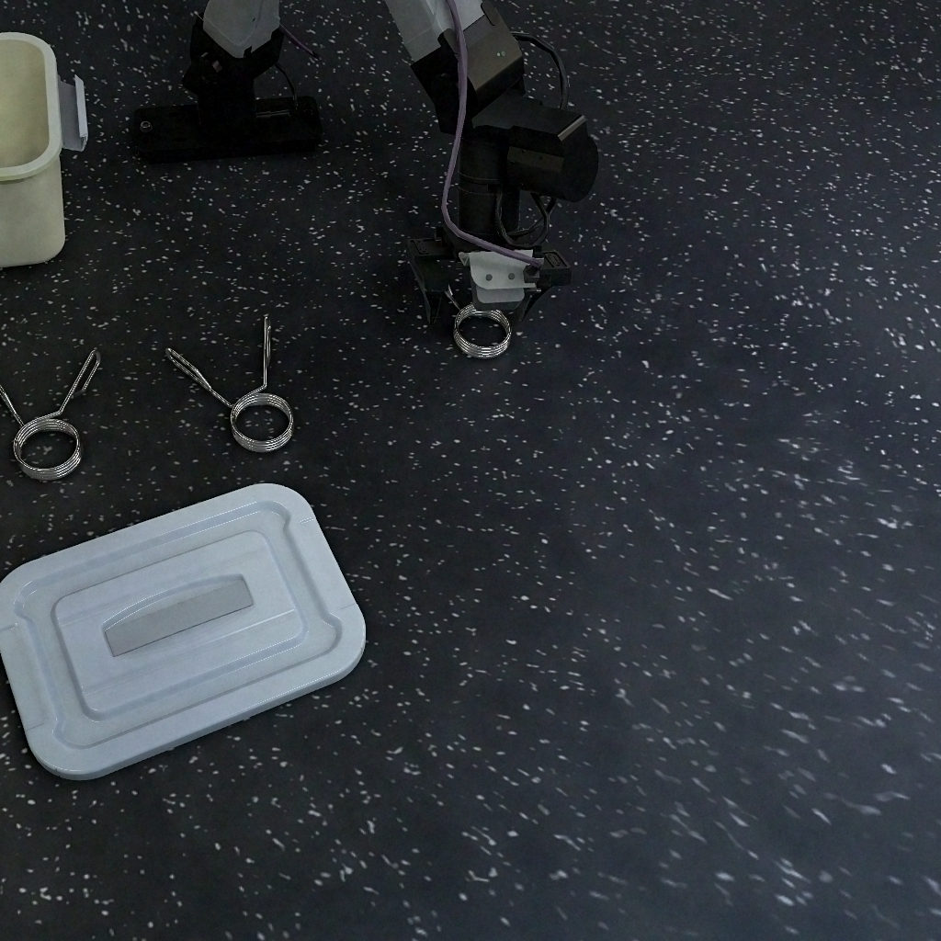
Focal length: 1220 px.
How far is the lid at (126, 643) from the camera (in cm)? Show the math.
True size ≈ 28.2 cm
Endpoints: (11, 690), (336, 560)
Size in the image = √((336 - 11)² + (690 - 560)²) = 350 px
Depth = focal length · true size / size in the image = 1220 · 28.2 / 350 = 98.3 cm
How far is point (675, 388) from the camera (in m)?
1.221
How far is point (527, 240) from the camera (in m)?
1.131
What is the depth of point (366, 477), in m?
1.132
